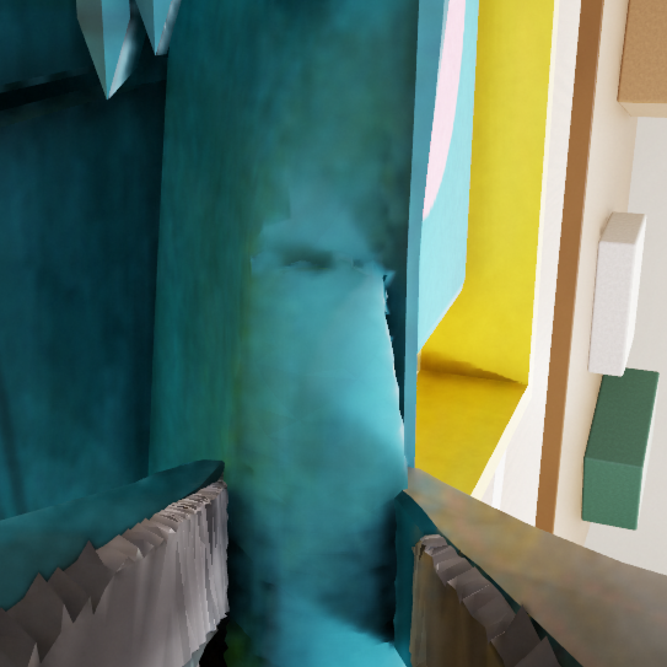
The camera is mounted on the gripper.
Prompt: How far away does point column 428, row 383 sit from the point where this was shot? Reply in plain English.
Response: Looking through the camera, point column 428, row 383 is about 29.7 centimeters away.

Prompt: point column 329, row 135 vs point column 608, row 515, which is further away
Reply in plain English.
Response: Comparing how far point column 329, row 135 and point column 608, row 515 are from the camera, the farther is point column 608, row 515.

Prompt: How far from point column 608, row 515 is point column 123, row 6? Reply in plain English.
Response: The real-world distance between point column 123, row 6 and point column 608, row 515 is approximately 158.4 centimeters.

